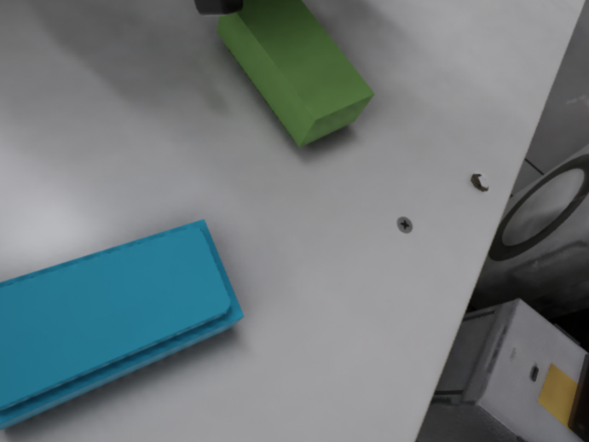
- Say whether the blue toy brick at (176,294) is located less than 50 millimetres from the camera that shot this. (Y/N)
- N
- Say whether pixel (334,29) is located less than 400 millimetres from the camera that shot this. (Y/N)
- Y
- Say whether the green toy brick at (295,65) is located less than 90 millimetres from the camera that shot this. (Y/N)
- N
- Say whether pixel (200,68) is located less than 400 millimetres from the camera that shot this. (Y/N)
- Y
